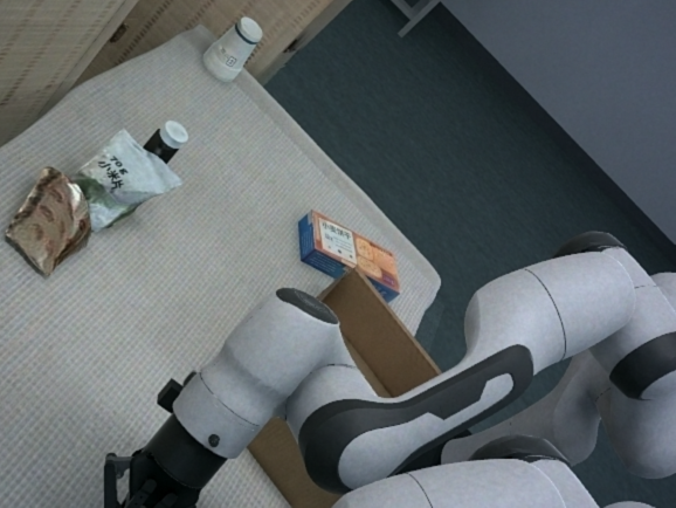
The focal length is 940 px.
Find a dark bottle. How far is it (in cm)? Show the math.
Location: (160, 146)
Opposite edges: (150, 138), (173, 156)
Apparent size = √((173 - 150)² + (156 - 138)²) = 29 px
True size ≈ 4.2 cm
Distance = focal length × true size / apparent size = 940 × 4.2 / 29 = 136.1 cm
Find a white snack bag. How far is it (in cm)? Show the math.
Location: (128, 167)
Opposite edges: (103, 148), (137, 206)
Apparent size = √((137 - 103)² + (206 - 148)²) = 67 px
True size ≈ 10.1 cm
Distance = focal length × true size / apparent size = 940 × 10.1 / 67 = 141.7 cm
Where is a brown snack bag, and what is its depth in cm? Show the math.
Location: (60, 230)
Opposite edges: (22, 250), (81, 191)
Apparent size = √((81 - 22)² + (250 - 191)²) = 83 px
True size ≈ 11.7 cm
Distance = focal length × true size / apparent size = 940 × 11.7 / 83 = 132.5 cm
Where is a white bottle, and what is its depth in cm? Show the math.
Location: (222, 55)
Opposite edges: (216, 41), (243, 66)
Apparent size = √((243 - 216)² + (66 - 41)²) = 37 px
True size ≈ 6.9 cm
Distance = focal length × true size / apparent size = 940 × 6.9 / 37 = 175.3 cm
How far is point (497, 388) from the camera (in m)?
0.953
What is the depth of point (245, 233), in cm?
161.1
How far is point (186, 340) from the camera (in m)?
1.385
